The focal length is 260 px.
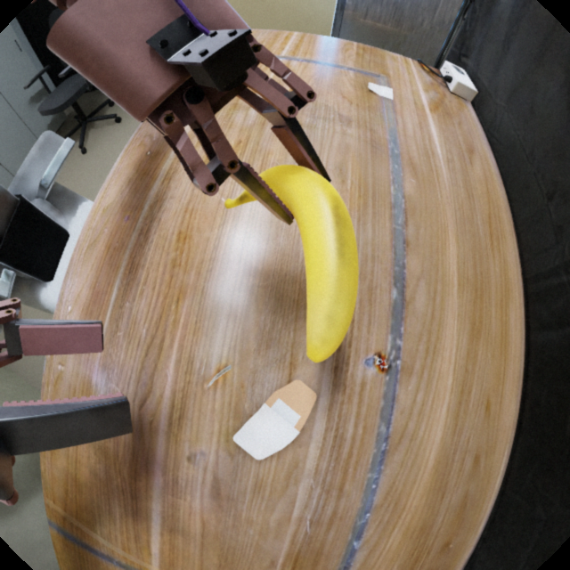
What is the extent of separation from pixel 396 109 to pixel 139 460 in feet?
2.37

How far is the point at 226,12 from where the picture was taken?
8.2cm

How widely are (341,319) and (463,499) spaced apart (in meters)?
0.39

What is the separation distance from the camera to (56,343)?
113 millimetres

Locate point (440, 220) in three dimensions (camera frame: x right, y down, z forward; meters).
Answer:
(0.236, -0.098, 0.342)

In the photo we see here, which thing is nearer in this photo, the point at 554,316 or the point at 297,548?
the point at 297,548

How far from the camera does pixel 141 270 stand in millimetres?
302

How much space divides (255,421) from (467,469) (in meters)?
0.32

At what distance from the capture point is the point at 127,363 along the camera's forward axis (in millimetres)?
270

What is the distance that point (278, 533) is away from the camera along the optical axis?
8.68 inches

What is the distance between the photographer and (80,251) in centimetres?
30.5

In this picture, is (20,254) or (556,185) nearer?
(556,185)

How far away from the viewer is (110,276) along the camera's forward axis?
29.8cm

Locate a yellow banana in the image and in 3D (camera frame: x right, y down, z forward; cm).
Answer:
(334, 249), at (2.9, -2.1, 15.0)

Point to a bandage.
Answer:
(279, 433)

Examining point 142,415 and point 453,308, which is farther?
point 453,308

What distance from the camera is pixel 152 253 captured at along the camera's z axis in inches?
12.16

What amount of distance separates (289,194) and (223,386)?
213 mm

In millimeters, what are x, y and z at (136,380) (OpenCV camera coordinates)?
(-178, 115, 266)
